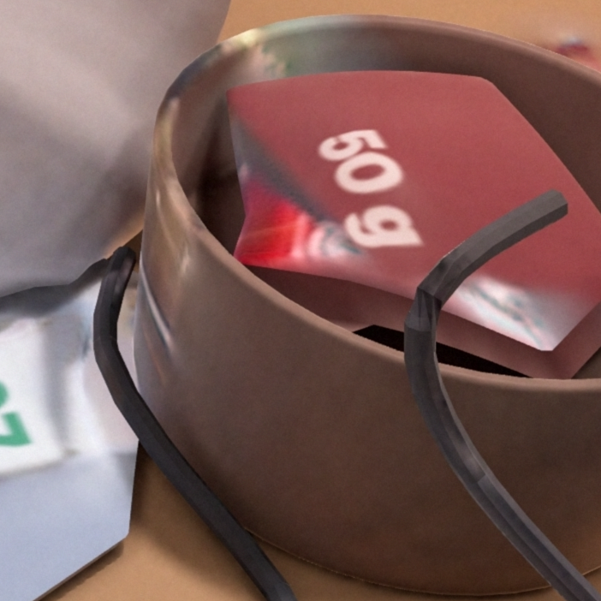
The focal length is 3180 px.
The distance from the camera to point x=503, y=318 is 25.6 inches.
The distance between the camera and point x=224, y=209 comes out to 28.0 inches.
Seen from the camera, point x=589, y=300 lies at a depth of 26.2 inches.
Going straight from point x=503, y=318 to point x=224, y=209 covers 3.5 inches.
